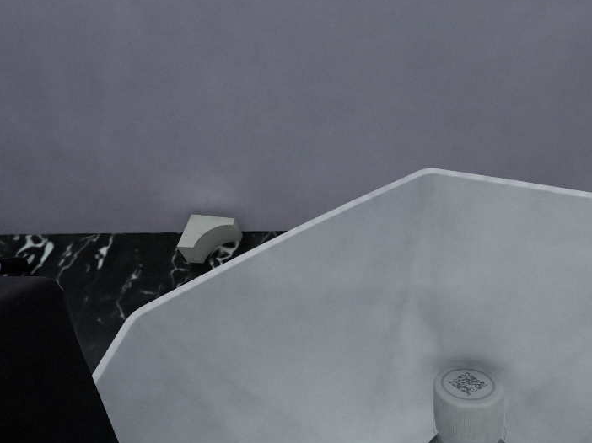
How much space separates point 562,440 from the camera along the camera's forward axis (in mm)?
209

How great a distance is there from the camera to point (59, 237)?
0.515 m

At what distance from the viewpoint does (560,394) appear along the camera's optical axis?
188 millimetres

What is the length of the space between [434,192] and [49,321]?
0.378ft

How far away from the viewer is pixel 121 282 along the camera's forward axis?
467 mm

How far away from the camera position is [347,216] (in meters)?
0.119

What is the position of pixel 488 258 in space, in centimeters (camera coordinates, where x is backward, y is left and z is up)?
(-13.9, -6.6, -1.3)

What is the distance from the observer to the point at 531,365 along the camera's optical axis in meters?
0.183

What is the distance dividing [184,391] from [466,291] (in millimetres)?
103

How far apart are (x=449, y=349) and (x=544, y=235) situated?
0.094 meters

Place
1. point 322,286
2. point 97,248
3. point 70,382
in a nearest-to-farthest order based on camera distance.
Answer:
point 70,382, point 322,286, point 97,248

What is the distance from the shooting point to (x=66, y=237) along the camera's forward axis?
51.3 cm

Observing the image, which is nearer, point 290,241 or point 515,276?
point 290,241

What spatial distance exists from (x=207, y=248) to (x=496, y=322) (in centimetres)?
34.3

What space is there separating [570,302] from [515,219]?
4.7 centimetres

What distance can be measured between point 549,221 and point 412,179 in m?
0.042

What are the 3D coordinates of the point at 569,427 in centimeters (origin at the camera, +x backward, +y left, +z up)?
(-19.8, -13.4, -10.1)

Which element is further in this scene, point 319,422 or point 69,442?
point 319,422

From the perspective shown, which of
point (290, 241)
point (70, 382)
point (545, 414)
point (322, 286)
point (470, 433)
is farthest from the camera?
point (545, 414)

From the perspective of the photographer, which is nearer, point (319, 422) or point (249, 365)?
point (249, 365)

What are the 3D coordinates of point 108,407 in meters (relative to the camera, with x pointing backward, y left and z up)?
(-0.105, 0.042, -0.042)

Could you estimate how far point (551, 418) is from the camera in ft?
0.669

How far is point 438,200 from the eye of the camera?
12.7cm
